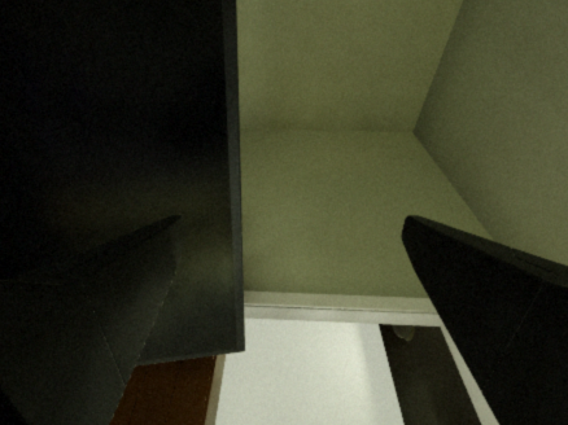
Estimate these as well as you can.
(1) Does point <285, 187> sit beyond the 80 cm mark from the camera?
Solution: Yes
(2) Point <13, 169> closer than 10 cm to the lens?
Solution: No
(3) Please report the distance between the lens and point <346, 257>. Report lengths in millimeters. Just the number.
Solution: 1328
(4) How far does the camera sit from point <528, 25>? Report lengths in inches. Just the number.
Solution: 52.2
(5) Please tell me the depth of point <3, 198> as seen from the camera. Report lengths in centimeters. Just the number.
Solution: 18.1
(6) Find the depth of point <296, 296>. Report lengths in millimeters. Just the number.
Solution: 1141
